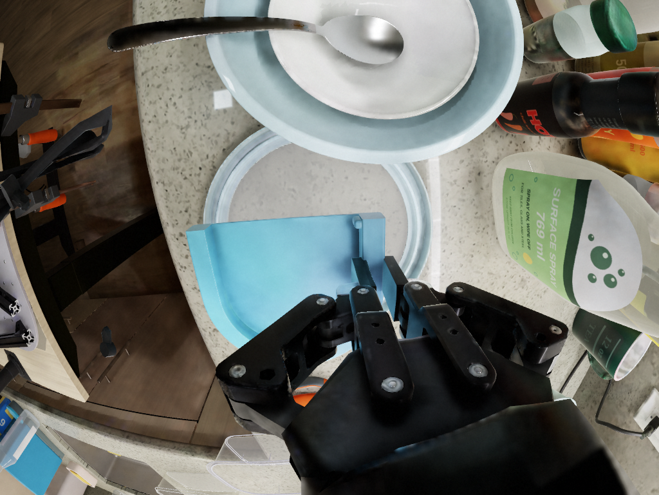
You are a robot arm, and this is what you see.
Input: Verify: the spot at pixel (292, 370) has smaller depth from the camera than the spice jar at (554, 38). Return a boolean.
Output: True
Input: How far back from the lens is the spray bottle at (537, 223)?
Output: Around 164mm
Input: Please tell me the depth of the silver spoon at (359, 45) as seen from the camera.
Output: Around 168mm
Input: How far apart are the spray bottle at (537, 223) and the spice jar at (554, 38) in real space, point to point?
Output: Around 151mm
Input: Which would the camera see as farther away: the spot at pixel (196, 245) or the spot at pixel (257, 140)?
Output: The spot at pixel (257, 140)
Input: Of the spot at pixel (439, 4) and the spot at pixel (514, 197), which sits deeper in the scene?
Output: The spot at pixel (514, 197)
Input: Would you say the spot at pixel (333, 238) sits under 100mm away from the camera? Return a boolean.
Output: False
